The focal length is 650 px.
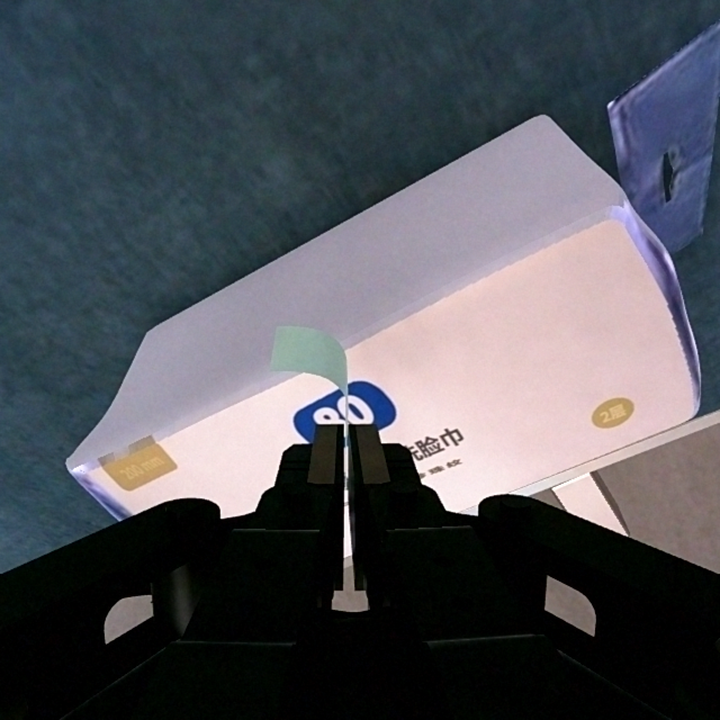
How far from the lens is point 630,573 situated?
3.50 inches

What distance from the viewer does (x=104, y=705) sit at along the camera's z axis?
67mm

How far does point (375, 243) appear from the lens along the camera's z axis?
242mm

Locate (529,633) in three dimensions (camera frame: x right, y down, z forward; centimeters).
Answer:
(1.8, 2.9, 6.8)

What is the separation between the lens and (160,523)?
102 millimetres

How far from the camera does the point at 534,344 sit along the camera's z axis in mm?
203

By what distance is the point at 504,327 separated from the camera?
0.199m

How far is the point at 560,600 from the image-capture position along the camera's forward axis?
5.633 feet

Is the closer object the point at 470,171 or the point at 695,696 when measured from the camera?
the point at 695,696

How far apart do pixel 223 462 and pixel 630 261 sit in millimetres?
148

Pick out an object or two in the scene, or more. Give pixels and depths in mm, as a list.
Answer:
- light teal strip [318, 350]: 142 mm

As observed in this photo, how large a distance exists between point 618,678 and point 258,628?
53 millimetres

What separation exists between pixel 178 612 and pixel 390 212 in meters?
0.187

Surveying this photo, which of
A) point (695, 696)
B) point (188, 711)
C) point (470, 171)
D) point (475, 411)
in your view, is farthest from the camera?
point (470, 171)

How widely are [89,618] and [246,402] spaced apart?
13.0 cm

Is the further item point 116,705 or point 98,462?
point 98,462

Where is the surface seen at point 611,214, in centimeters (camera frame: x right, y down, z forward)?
(6.9, -4.0, 17.9)

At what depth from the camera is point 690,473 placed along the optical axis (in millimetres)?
1441
